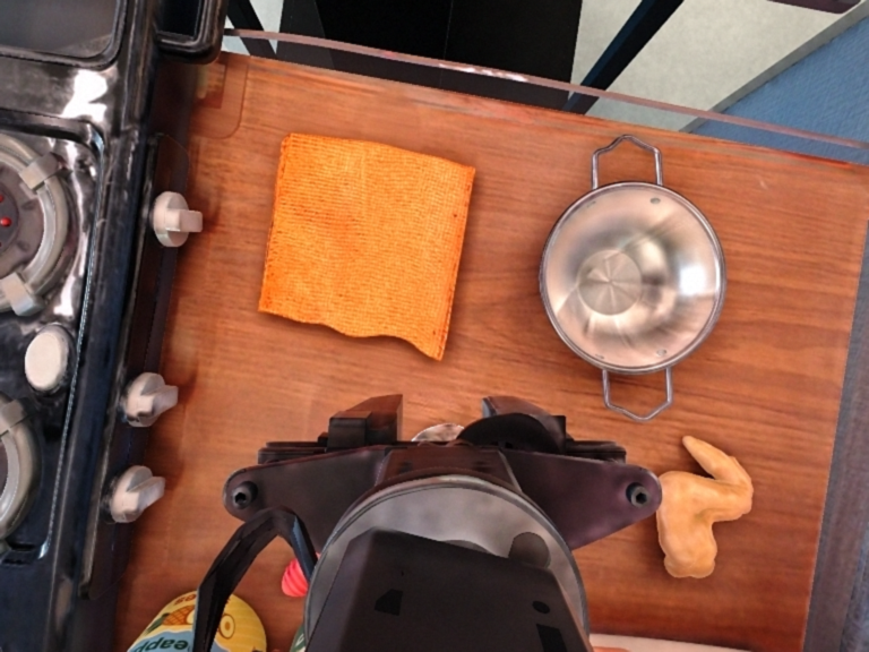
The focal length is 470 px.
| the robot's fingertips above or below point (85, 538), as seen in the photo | above |
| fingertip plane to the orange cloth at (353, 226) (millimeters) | 84 |
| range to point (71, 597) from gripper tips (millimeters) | 198 |
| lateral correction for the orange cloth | left |
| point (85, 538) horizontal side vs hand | left |
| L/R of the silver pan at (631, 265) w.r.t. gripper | right |
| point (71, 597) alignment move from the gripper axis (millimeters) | left by 170; down by 90 |
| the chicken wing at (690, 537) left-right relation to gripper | right |
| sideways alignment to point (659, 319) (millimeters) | right by 125 |
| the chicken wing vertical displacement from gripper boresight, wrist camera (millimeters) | down by 79 |
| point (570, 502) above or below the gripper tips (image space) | below |
